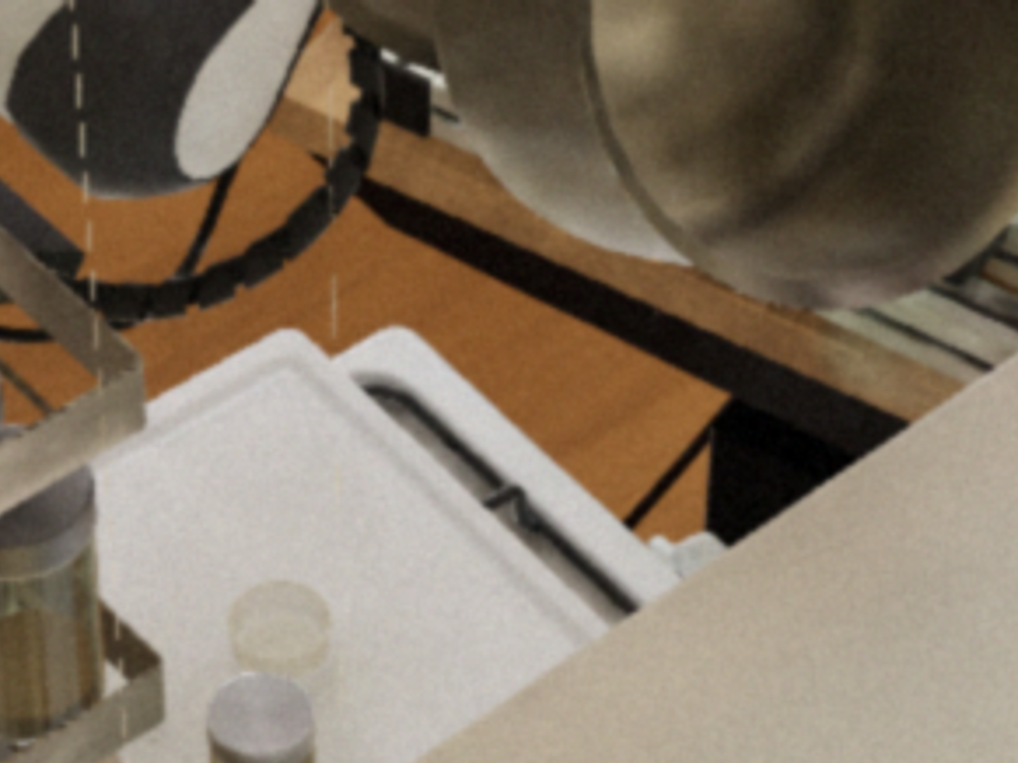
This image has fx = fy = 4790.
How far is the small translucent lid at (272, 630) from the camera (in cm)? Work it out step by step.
Actual size: about 4.3 cm
Opposite edges: (228, 630), (327, 630)
Size in pixels = 327 - 228 = 99 px
Depth = focal length * actual size / size in pixels = 4790 * 4.3 / 99 = 208.1 cm
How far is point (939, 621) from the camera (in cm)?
125.4
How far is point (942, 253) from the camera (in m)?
1.246
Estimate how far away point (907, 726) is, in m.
1.232
